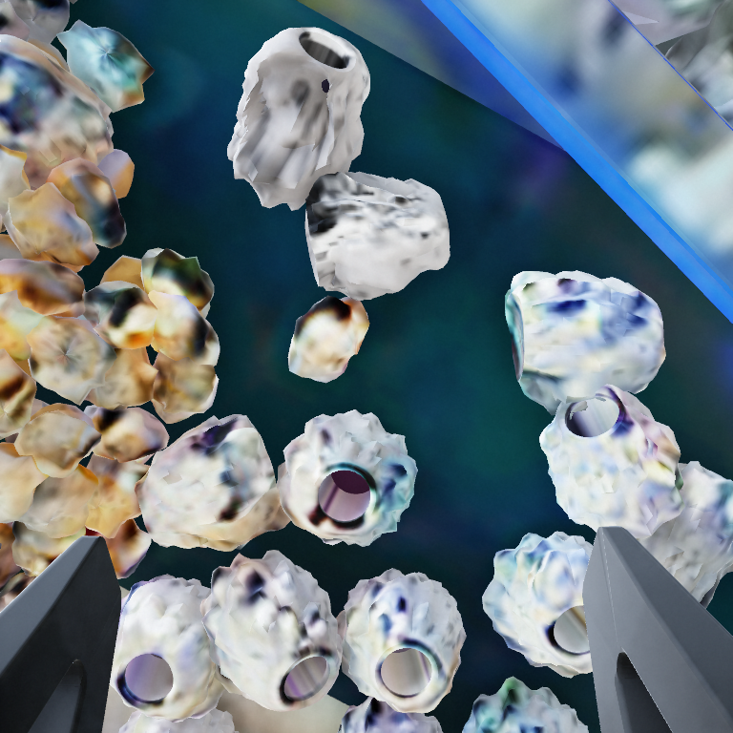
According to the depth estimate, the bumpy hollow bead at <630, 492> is 21.3 cm from the camera.
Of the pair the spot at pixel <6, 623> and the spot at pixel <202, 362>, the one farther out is the spot at pixel <202, 362>.
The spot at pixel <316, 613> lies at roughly 22.9 cm from the camera.
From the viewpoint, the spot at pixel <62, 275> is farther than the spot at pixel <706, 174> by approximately 4.6 cm.
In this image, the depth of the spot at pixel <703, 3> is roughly 19.3 cm.
